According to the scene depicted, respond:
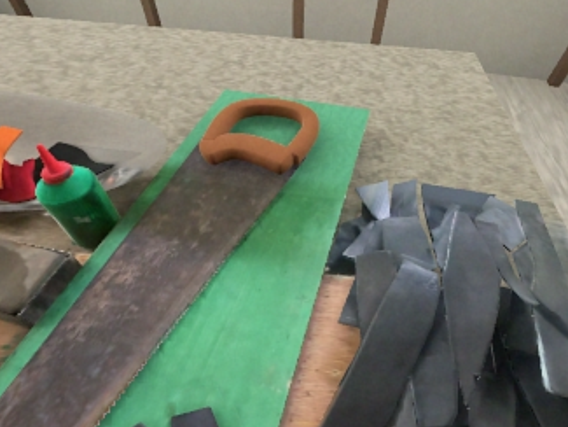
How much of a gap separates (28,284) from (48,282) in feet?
0.042

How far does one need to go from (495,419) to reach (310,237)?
0.217 meters

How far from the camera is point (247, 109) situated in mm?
483

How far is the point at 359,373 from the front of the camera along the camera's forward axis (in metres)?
0.235

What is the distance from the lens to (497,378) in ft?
0.819

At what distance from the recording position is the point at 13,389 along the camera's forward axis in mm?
272

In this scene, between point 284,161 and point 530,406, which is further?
point 284,161

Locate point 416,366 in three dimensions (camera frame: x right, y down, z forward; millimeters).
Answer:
(99, 111, 234)

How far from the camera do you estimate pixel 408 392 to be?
0.743ft

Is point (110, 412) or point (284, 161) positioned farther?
point (284, 161)

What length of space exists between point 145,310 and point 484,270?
29.1 centimetres

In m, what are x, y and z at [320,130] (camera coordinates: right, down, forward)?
(0.059, -0.119, 0.478)

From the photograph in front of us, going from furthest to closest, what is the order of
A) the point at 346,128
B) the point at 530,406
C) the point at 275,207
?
the point at 346,128 → the point at 275,207 → the point at 530,406

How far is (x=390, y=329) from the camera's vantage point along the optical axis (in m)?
0.244

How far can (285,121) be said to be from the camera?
493 mm

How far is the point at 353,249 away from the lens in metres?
0.351

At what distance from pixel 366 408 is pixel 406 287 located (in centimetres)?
9.2
